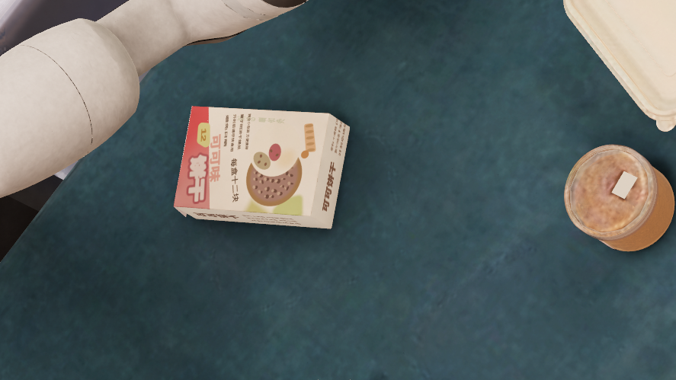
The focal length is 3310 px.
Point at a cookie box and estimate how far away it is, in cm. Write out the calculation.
Location: (230, 167)
Opposite edges: (182, 160), (342, 172)
Apparent span = √((342 - 182)² + (172 - 160)²) = 160 px
Real span ≈ 15.8 cm
Depth = focal length × real span / apparent span = 3310 × 15.8 / 160 = 326.9 cm
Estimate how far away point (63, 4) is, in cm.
337.6
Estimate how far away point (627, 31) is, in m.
2.98
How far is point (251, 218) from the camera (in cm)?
313.3
